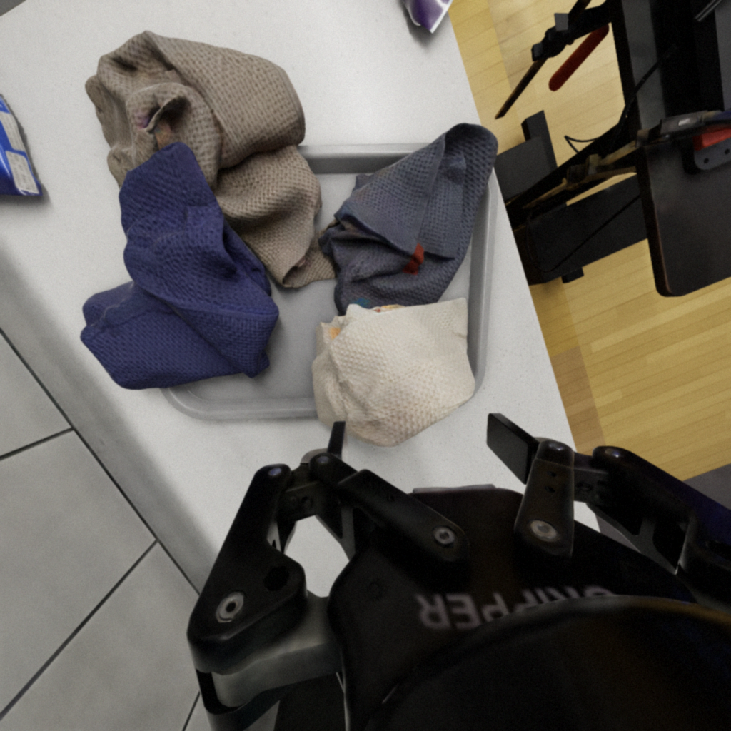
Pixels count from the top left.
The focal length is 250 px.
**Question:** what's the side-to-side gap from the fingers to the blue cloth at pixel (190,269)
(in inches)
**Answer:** 7.8 inches left

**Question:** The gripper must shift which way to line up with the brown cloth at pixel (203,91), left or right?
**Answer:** Left

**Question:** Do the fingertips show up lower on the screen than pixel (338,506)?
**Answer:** No

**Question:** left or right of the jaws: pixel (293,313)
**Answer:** Left

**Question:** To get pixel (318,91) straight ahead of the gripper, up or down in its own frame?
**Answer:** Up

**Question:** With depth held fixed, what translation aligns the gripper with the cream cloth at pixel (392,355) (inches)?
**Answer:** 0.1 inches left; 1.2 inches up

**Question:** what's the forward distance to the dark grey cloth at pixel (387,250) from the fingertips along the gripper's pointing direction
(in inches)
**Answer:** Around 5.2 inches

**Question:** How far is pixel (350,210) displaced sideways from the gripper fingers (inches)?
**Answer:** 1.7 inches left

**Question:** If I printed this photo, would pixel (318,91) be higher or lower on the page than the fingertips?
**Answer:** Higher

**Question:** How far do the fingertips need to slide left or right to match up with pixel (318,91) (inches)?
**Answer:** 3.1 inches left

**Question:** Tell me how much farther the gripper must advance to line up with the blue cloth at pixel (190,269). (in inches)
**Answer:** Around 4.2 inches

